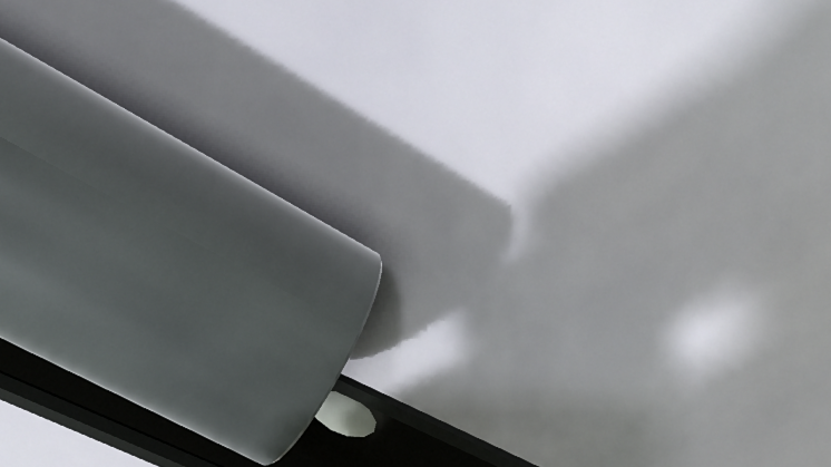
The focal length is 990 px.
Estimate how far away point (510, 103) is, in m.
0.091
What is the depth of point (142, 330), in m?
0.077
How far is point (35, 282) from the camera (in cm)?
7.5
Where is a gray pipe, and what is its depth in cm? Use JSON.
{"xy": [119, 285], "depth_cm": 7.6}
